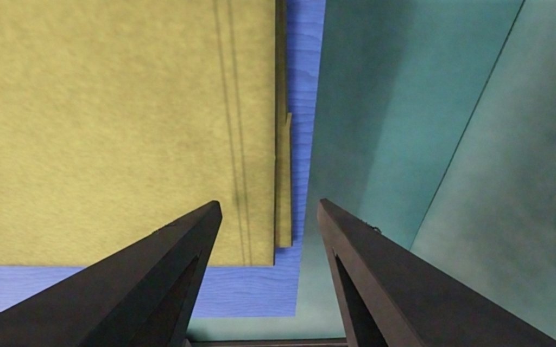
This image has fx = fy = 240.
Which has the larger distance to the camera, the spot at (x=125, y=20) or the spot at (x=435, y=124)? spot at (x=435, y=124)
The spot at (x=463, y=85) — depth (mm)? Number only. 165
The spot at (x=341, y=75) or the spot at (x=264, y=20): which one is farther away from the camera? spot at (x=341, y=75)
